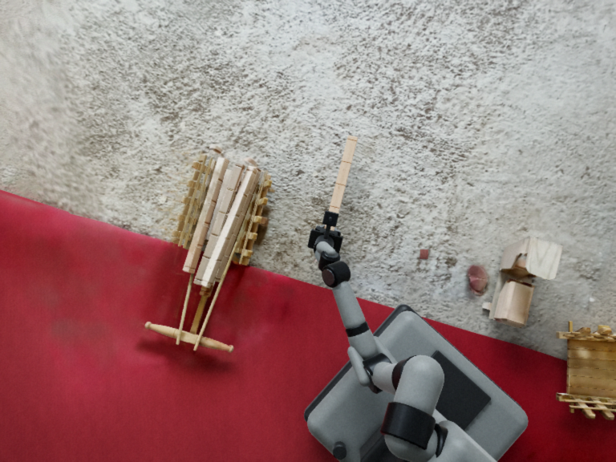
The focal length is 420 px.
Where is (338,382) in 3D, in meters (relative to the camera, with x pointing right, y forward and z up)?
(0.093, 1.275, -0.456)

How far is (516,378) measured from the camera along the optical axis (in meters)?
1.38

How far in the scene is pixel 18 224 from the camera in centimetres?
154.0

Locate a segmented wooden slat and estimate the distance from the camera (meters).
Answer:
(339, 184), 1.403 meters

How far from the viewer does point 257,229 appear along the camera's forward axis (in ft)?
4.75

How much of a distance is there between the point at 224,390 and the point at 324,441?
40.0 cm

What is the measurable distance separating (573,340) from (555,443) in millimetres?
339

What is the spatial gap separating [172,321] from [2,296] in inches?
25.27

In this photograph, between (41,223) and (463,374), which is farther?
(41,223)

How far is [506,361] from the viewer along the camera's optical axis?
4.548 feet

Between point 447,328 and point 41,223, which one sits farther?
point 41,223

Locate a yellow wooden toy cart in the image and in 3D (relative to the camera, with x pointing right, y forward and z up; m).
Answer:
[592,362], at (0.893, 1.326, -0.414)

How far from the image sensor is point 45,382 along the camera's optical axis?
148.3 centimetres

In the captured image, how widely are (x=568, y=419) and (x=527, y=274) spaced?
0.48 metres

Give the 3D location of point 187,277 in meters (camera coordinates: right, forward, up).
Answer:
(-0.424, 1.483, -0.162)

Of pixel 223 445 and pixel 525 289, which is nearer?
pixel 525 289

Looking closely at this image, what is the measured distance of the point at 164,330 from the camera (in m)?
1.41

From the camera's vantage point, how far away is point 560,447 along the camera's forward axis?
4.426 ft

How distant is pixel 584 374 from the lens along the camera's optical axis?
4.336ft
